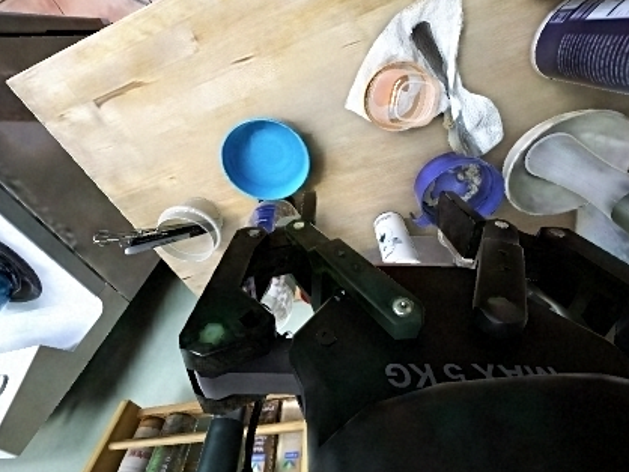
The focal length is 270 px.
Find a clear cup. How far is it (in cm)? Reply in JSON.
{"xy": [404, 98], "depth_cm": 26.5}
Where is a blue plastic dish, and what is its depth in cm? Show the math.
Position in the image: (255, 152)
Edge pixels: (221, 159), (309, 159)
Size in pixels = 309 - 221 = 88 px
True size ~ 11.7 cm
Distance from the camera = focal length * true size / size in pixels = 270 * 11.7 / 88 = 35.9 cm
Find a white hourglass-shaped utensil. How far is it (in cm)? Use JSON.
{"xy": [566, 166], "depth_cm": 31.9}
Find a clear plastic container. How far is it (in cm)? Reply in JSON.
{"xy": [199, 208], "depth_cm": 40.5}
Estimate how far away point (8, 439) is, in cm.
40.3
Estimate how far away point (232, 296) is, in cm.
7.9
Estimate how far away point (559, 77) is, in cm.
29.6
